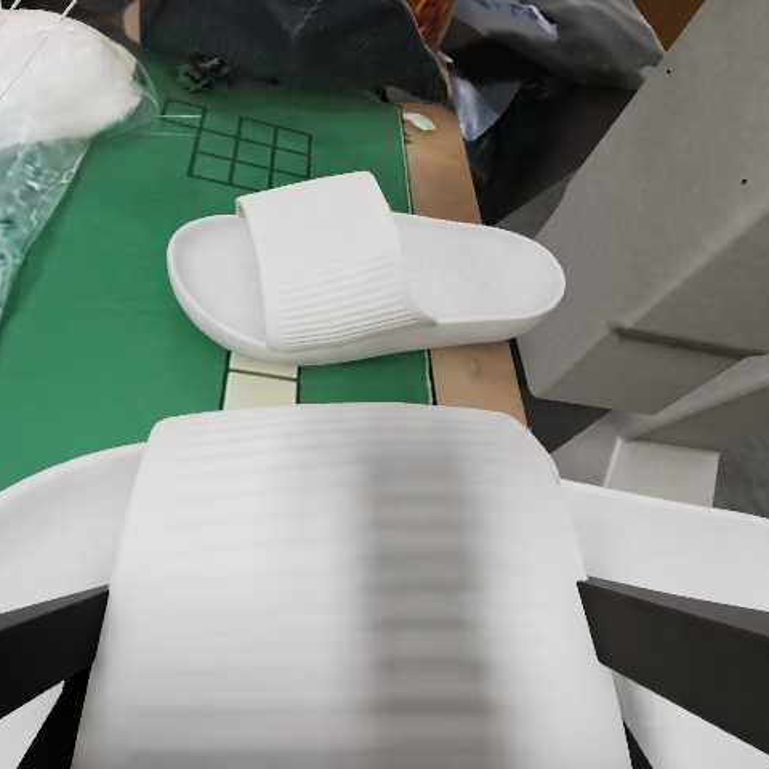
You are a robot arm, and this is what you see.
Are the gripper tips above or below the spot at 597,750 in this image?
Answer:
above
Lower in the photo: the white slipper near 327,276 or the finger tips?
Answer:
the finger tips
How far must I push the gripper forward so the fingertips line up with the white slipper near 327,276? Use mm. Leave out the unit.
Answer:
187
